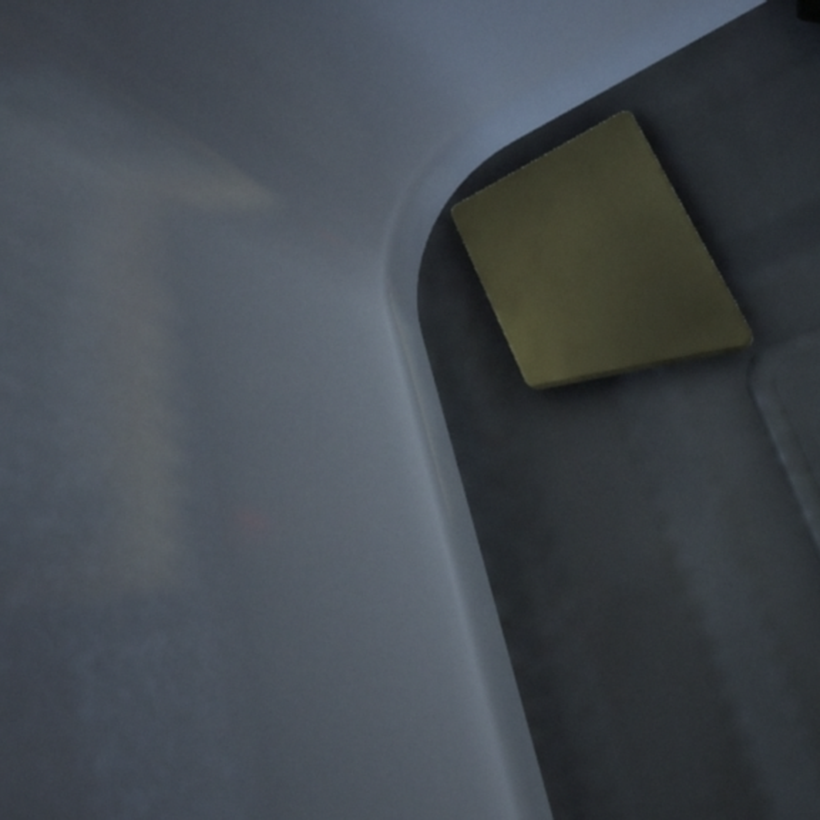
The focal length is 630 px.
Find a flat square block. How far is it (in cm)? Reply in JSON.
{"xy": [581, 299], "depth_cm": 9.6}
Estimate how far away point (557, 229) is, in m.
0.099
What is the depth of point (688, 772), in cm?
8.6
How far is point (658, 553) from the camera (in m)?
0.091
